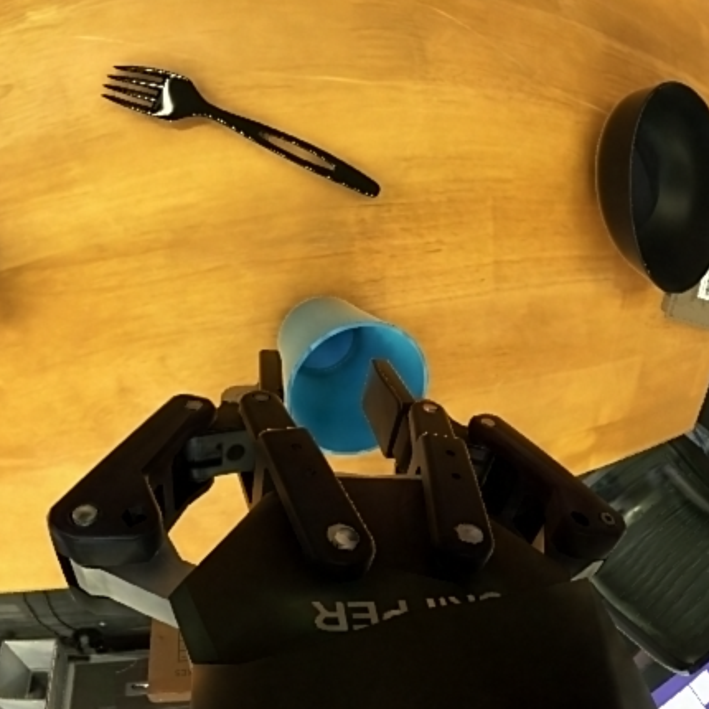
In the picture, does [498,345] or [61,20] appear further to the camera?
[498,345]

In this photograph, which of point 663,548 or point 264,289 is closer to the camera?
point 264,289

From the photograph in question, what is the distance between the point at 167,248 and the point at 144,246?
14mm

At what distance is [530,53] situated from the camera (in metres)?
0.267

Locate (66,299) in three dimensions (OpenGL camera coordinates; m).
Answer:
(-0.175, 0.040, -0.233)

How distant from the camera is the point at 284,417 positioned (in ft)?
0.368

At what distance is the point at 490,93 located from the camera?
0.890 ft

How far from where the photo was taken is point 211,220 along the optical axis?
24.9cm

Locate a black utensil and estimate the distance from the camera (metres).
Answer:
(172, 93), 0.201 metres

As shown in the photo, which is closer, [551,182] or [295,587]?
[295,587]

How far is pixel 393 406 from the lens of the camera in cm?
14.5

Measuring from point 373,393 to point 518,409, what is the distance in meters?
0.273

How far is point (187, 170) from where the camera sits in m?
0.233

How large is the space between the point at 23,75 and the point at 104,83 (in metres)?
0.052

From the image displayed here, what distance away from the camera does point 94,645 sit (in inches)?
46.88

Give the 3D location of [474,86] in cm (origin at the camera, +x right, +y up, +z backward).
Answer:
(9.1, 18.5, -26.6)

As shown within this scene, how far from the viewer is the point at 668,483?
89.8 centimetres

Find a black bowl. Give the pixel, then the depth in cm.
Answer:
(642, 213), 34.9 cm

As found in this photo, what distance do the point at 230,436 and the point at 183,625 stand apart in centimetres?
6.0
